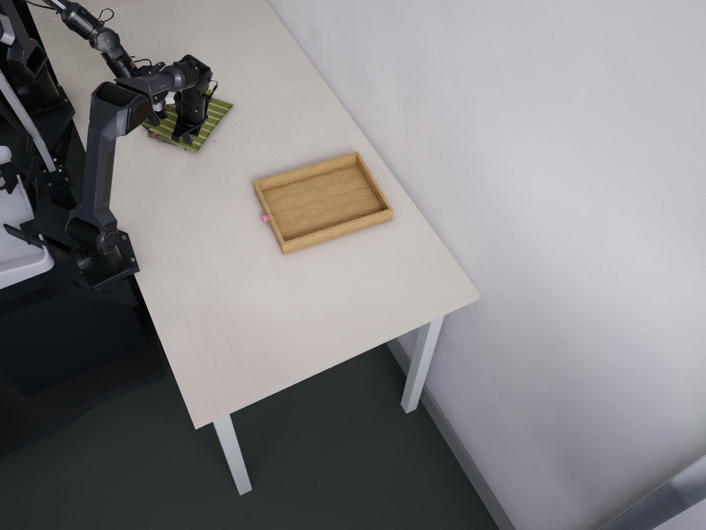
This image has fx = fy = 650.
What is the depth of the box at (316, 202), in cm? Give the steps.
True size: about 30.5 cm
Opposite edges: (262, 220), (376, 183)
Size in pixels = sqrt((376 - 262)^2 + (220 - 183)^2) = 120 px
Distance from the camera = focal length * true size / size in pixels = 650 * 30.5 / 120 = 165.2 cm
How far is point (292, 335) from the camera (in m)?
1.45
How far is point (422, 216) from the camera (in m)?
1.65
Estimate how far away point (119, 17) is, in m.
2.07
